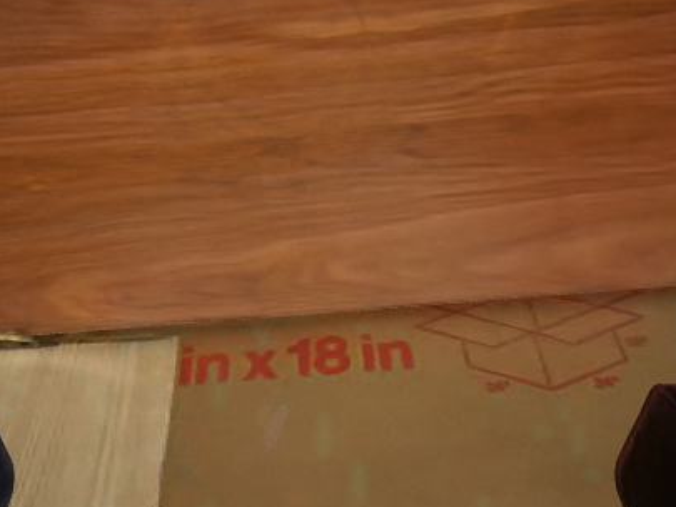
Looking at this photo, is pixel 100,115 or pixel 19,314 farther from where the picture was taken? Answer: pixel 19,314
Let me know whether pixel 299,326 is farther from the camera than 20 centimeters. Answer: yep
By how much does the camera's distance to pixel 363,230 exceed its distance to pixel 65,124? Answer: 6.2 centimeters
What distance separates pixel 559,396 from the camera? Answer: 42.2 centimeters
If I drew a straight line from pixel 299,326 to pixel 19,314, how long would it be? Answer: 19.2 centimeters
How far is pixel 100,115 from pixel 580,469? Answer: 33.1 centimeters
Estimate the distance from the camera to pixel 580,469. Answer: 38.6 centimeters
How far off is pixel 559,396 from pixel 65,124? Answer: 33.3 centimeters
